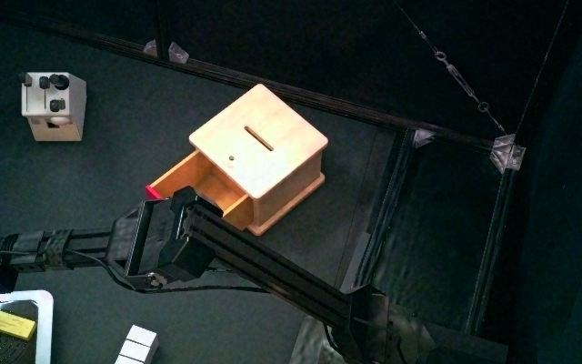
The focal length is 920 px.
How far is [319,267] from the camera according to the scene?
4.509 ft

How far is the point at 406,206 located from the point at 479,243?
0.13 m

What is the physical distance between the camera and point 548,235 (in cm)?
112.7

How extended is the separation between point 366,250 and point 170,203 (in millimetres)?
454

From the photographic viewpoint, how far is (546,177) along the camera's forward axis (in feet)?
3.72

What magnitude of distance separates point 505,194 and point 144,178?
566 mm

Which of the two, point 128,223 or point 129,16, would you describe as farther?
point 129,16

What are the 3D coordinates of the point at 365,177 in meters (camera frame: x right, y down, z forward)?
(0.118, -0.007, 1.463)

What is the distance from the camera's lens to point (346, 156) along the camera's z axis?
4.864 feet

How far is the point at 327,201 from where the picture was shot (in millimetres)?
1437

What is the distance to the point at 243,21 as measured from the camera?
144.5cm

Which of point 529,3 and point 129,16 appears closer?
point 529,3

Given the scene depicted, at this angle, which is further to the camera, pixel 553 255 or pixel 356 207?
pixel 356 207

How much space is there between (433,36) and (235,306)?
486 mm

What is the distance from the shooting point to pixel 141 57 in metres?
1.57

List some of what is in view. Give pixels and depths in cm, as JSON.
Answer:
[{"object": "white segmented block", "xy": [143, 356], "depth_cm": 125.2}, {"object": "toy omelette slice", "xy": [6, 322], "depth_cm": 126.3}, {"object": "toy sharpening steel", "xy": [59, 80], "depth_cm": 133.2}, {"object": "toy knife", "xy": [25, 80], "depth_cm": 132.9}]

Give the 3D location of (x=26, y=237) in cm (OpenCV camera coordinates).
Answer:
(-31.1, 6.6, 108.6)

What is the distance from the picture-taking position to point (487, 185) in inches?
57.63
